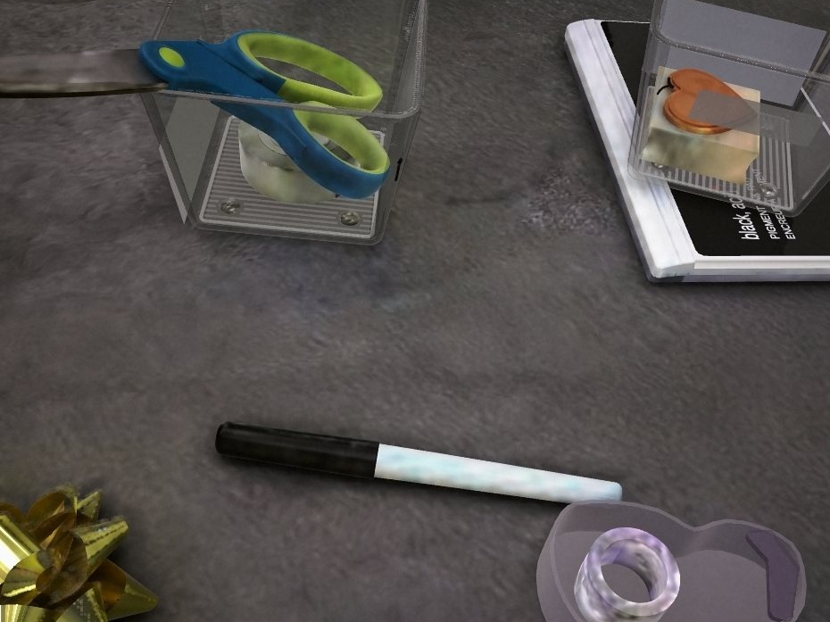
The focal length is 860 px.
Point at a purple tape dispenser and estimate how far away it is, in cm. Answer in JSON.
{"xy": [626, 563], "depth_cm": 28.5}
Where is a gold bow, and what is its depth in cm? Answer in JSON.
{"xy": [54, 594], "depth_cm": 24.9}
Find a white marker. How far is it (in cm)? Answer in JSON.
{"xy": [461, 476], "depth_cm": 29.1}
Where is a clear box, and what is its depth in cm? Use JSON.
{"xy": [792, 85], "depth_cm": 33.2}
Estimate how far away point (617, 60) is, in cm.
46.2
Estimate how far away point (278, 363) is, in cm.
32.5
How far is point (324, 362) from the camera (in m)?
0.33
